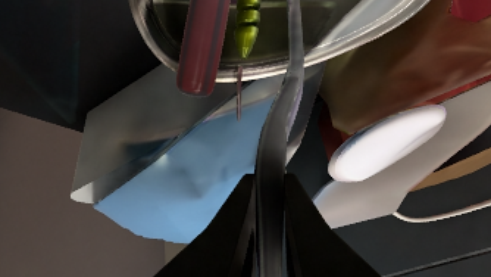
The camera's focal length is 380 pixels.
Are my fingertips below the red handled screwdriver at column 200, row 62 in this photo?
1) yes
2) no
1) yes
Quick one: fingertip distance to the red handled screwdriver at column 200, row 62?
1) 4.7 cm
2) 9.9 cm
1) 4.7 cm
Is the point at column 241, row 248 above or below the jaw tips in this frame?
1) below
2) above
1) below
